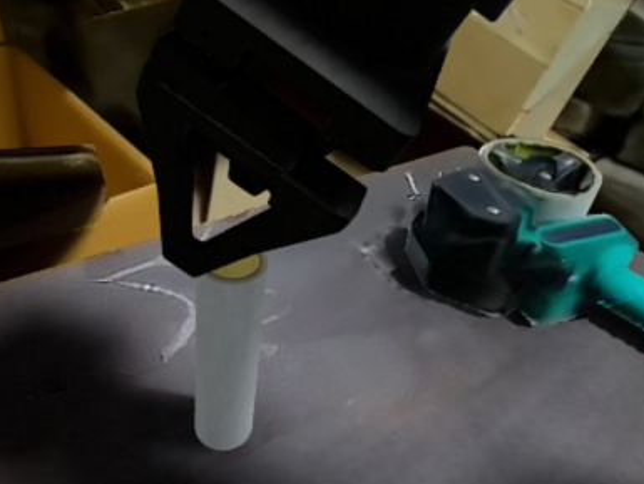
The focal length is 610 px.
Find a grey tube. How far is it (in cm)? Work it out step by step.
Pixel: (228, 412)
Edges: (196, 351), (259, 351)
Apparent size = 259 - 196 = 63 px
True size ≈ 2.8 cm
Depth = focal length · true size / apparent size = 610 · 2.8 / 63 = 27.1 cm
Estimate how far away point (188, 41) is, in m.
0.154
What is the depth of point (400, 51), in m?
0.163
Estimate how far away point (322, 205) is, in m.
0.160
